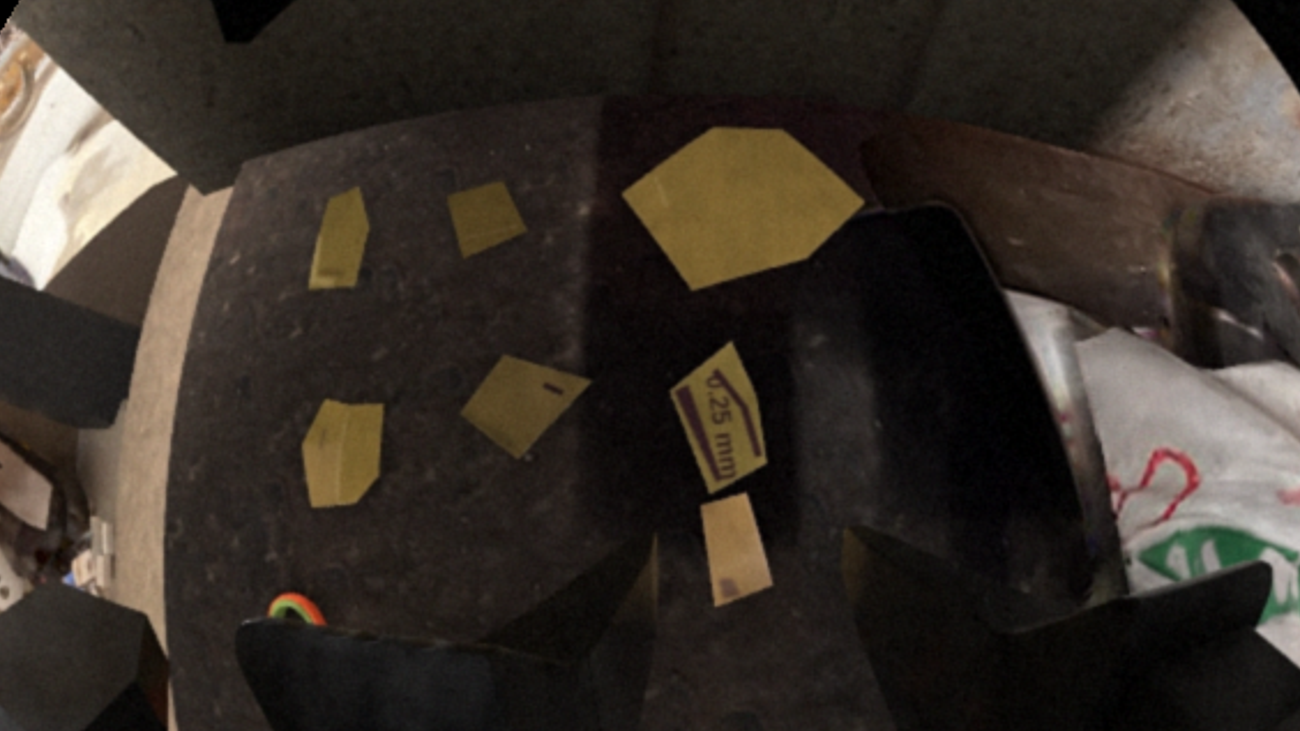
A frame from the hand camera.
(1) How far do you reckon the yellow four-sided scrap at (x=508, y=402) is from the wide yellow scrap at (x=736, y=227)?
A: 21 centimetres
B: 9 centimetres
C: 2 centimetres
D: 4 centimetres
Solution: B
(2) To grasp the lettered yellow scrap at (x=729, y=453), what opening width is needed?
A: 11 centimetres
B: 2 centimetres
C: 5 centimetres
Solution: B
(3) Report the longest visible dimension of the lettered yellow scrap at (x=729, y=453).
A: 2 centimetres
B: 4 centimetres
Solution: B
